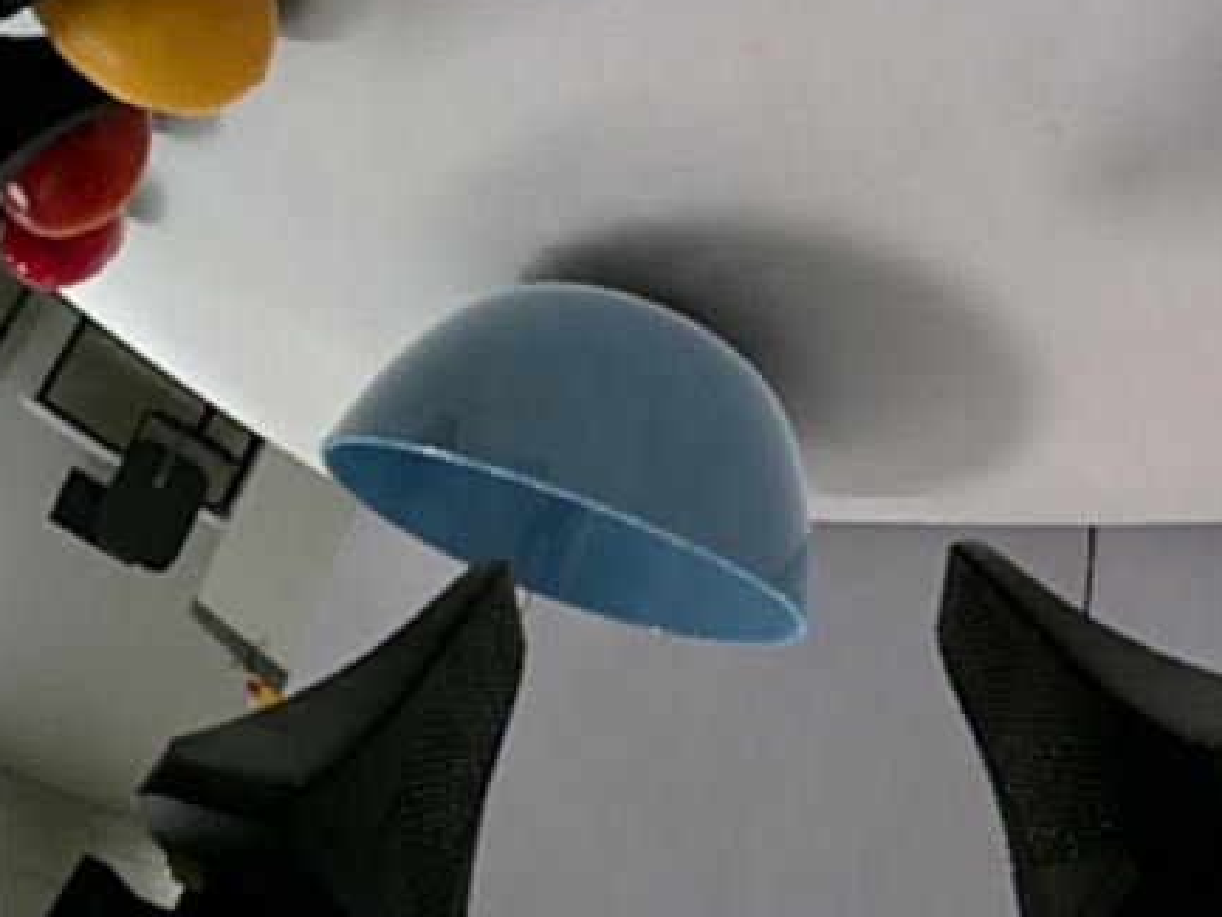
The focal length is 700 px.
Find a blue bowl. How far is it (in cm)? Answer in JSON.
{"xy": [650, 433], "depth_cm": 19.1}
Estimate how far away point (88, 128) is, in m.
0.178
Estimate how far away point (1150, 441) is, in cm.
24.7
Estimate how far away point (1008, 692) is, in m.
0.090
